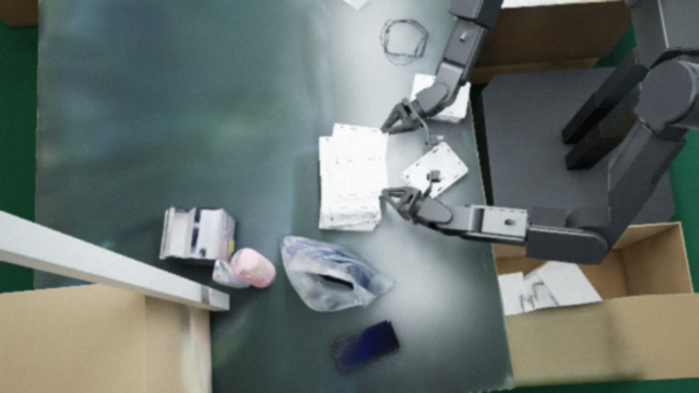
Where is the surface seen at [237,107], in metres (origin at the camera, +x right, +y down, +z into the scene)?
(-0.313, -0.249, 1.752)

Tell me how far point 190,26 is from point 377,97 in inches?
23.12

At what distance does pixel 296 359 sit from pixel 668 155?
0.971m

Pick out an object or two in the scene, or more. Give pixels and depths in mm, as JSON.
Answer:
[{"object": "large clear plastic bag", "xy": [323, 269], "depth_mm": 1434}]

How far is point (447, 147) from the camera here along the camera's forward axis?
167.6cm

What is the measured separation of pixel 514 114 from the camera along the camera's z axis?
2.225 metres

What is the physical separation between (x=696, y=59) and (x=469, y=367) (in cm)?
85.8

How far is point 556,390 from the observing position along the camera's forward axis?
2.233m

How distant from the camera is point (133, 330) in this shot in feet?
3.812

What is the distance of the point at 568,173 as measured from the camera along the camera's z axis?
2.166 meters

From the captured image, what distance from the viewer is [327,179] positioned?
1600mm

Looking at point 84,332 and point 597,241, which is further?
point 597,241

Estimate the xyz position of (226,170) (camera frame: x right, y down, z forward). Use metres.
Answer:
(-0.335, -0.070, 1.709)

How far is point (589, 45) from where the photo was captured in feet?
7.291

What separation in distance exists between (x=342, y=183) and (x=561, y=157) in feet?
3.170

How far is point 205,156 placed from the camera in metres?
1.722

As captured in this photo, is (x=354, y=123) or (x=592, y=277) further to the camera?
(x=592, y=277)

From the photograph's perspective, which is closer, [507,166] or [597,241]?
[597,241]
